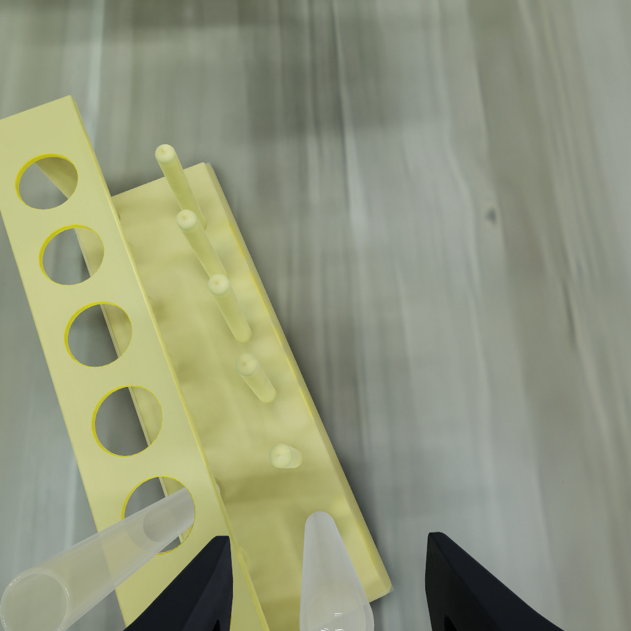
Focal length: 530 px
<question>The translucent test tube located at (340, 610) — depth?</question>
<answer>~91 mm</answer>
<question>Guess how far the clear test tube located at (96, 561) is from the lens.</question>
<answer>~112 mm</answer>
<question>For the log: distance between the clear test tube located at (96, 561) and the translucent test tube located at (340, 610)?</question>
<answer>~55 mm</answer>
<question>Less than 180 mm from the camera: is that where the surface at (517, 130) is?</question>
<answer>no</answer>
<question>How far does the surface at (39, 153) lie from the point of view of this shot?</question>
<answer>~198 mm</answer>
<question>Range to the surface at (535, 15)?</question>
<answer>~321 mm</answer>
